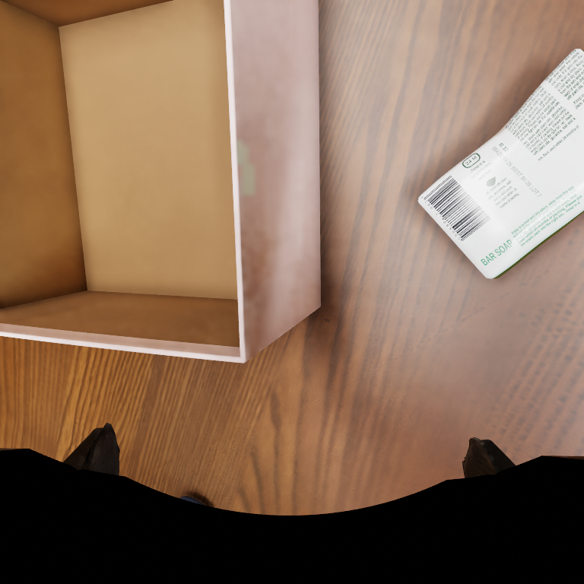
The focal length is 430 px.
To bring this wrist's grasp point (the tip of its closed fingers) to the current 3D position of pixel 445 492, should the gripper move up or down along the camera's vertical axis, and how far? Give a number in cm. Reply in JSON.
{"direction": "up", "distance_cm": 3.3}

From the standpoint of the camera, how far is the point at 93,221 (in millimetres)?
306

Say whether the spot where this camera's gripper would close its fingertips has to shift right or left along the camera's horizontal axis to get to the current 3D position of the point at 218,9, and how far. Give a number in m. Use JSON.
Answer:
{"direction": "left", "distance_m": 0.041}

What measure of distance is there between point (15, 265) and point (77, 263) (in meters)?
0.05

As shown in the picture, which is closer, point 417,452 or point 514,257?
point 514,257

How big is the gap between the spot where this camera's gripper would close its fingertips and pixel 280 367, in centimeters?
16.1

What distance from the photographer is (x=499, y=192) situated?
0.619 ft

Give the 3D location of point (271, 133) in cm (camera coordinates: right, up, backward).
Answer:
(-0.8, 6.5, -17.7)

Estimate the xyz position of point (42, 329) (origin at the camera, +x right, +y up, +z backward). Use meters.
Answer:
(-0.123, -0.019, -0.212)

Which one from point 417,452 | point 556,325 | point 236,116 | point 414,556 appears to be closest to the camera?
point 414,556

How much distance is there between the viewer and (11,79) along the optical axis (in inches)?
10.19

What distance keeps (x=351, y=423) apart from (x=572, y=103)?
0.646ft

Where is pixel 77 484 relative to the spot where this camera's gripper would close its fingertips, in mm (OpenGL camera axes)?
(-7, 34, 100)

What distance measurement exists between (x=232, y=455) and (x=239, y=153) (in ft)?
0.73

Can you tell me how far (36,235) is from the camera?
0.917 feet

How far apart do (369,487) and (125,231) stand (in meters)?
0.23

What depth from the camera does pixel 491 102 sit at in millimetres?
208

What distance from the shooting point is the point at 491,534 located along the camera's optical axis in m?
0.02

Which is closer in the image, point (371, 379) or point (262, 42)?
point (262, 42)

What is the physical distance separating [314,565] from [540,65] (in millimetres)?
244

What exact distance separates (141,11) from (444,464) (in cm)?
32.6

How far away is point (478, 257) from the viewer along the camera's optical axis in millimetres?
199

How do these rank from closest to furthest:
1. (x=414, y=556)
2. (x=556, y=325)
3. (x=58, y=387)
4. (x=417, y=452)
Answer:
1. (x=414, y=556)
2. (x=556, y=325)
3. (x=417, y=452)
4. (x=58, y=387)

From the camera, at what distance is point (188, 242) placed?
0.920 ft

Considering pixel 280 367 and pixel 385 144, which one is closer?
pixel 385 144

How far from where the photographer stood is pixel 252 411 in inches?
11.38

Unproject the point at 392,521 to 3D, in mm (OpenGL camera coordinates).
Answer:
(4, -8, -16)
